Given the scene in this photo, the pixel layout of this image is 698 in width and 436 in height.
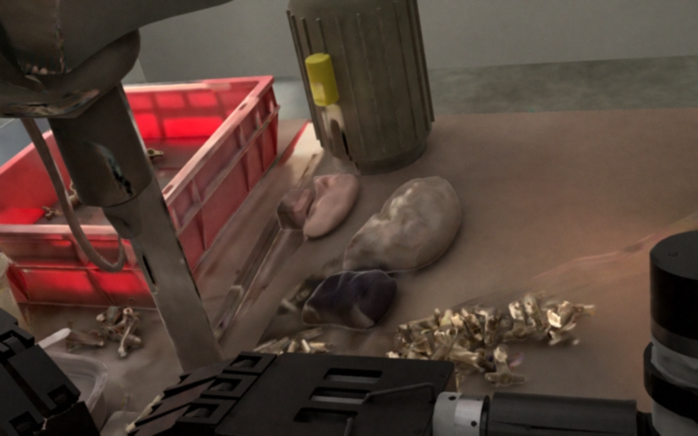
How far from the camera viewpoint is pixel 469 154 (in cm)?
109.9

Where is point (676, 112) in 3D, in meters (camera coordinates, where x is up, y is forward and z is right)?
(0.144, 1.088, 0.444)

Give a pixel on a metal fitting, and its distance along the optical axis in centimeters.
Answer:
(533,297), 80.2 centimeters

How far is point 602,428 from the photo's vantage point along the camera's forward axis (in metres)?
0.448

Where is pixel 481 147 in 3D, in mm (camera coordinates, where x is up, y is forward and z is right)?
(97, 1108, 183)

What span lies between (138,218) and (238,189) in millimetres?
511

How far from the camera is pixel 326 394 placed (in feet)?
1.808

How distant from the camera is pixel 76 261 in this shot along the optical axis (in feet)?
2.979

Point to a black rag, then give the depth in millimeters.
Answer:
[362,311], 818 millimeters

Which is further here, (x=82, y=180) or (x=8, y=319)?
(x=8, y=319)

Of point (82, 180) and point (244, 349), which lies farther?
point (244, 349)

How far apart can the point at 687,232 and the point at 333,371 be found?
0.820 ft

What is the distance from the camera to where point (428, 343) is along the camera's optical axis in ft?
2.544

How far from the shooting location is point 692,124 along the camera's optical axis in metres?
1.052

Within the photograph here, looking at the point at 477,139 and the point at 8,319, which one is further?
the point at 477,139

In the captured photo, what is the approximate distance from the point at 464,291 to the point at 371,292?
0.335 feet

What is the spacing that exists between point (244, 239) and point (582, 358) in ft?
1.518

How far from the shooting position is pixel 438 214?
3.020 ft

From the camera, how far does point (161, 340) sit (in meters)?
0.880
